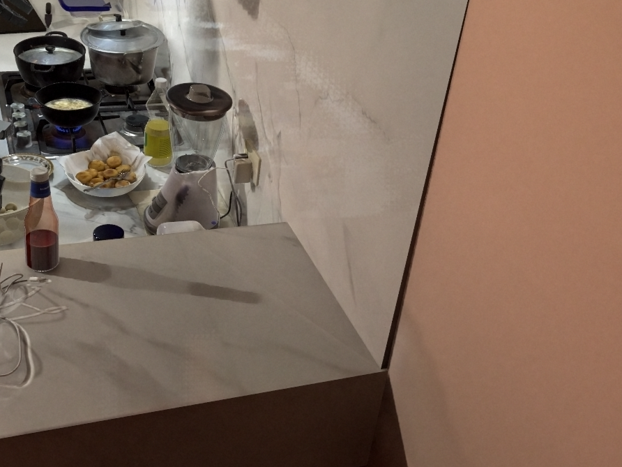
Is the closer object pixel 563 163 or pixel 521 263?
pixel 563 163

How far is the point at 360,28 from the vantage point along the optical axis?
1.500 meters

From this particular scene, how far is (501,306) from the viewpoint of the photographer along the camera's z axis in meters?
1.202

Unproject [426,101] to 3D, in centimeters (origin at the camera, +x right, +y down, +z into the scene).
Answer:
(17.1, -19.6, 132.0)

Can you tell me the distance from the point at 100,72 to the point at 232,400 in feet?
5.153

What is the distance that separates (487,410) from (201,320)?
1.863ft

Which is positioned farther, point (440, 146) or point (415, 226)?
point (415, 226)

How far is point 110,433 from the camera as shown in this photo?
1393mm

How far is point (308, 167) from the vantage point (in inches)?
69.84

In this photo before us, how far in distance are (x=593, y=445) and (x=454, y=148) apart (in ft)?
1.464

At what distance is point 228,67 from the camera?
2205 mm

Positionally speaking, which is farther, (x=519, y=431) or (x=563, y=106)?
(x=519, y=431)

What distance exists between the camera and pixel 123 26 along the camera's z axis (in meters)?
2.722

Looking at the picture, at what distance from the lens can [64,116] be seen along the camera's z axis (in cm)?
244.2

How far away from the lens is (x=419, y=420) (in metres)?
1.461

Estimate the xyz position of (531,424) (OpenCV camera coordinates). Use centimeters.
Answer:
(28.6, 24.6, 116.5)

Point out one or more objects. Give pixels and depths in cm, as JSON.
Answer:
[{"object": "blue-rimmed container", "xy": [86, 1], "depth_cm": 324.6}, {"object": "red ketchup bottle", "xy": [36, 257], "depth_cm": 163.8}, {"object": "black jug lid", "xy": [199, 95], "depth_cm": 202.5}, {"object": "black frying pan", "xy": [66, 98], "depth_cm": 258.1}, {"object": "large aluminium pot", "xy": [107, 65], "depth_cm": 269.6}]

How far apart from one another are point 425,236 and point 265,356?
368 millimetres
